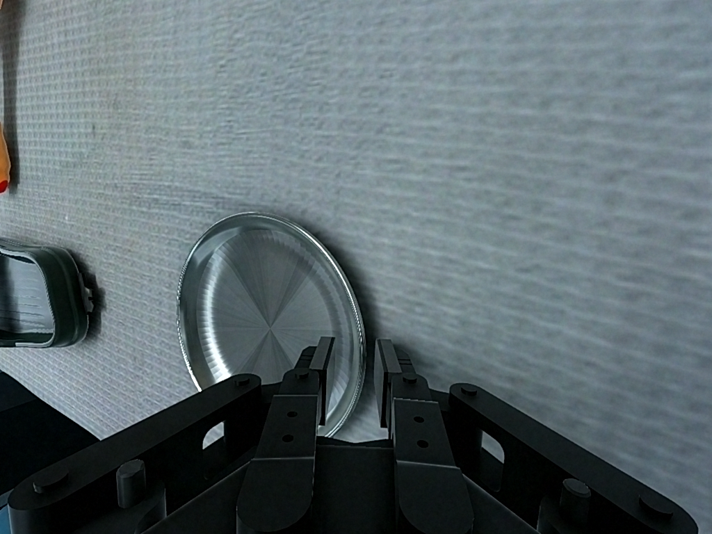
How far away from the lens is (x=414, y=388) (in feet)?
0.35

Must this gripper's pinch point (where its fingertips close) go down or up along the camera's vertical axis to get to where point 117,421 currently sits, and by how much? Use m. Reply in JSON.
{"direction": "down", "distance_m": 0.093}

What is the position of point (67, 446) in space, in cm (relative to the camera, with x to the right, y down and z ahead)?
(-51.3, 32.0, 58.7)

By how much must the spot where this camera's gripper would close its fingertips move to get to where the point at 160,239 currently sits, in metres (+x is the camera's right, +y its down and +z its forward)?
(-0.141, -0.064, 0.089)

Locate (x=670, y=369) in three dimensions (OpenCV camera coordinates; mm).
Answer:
(111, 36, 117)

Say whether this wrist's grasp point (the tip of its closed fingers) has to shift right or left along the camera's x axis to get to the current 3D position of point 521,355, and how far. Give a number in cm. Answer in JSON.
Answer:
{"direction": "right", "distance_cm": 7.0}

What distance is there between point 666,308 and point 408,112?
0.408ft

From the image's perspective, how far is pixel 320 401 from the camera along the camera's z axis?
4.57 inches

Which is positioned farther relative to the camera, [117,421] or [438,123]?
[117,421]

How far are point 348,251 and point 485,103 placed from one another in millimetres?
89

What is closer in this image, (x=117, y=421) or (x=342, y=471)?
(x=342, y=471)

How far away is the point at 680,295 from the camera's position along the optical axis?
113mm

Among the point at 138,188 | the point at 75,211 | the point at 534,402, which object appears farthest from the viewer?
the point at 75,211

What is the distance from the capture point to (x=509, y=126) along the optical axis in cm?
13.2

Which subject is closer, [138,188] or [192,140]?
[192,140]

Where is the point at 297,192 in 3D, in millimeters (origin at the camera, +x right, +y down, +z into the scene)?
(-32, -41, 181)

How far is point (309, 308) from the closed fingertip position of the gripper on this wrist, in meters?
0.05

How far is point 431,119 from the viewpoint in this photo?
14.5 cm

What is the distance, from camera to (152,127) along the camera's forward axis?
9.07 inches

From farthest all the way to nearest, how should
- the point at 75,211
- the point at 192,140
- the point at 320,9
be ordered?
the point at 75,211 → the point at 192,140 → the point at 320,9

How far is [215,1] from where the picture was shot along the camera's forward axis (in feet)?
0.63

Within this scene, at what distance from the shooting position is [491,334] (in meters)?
0.14

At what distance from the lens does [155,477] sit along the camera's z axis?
0.08m

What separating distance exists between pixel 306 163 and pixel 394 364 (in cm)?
11.3

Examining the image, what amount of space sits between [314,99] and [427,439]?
163mm

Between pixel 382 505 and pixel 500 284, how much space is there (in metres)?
0.10

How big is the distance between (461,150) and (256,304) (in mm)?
141
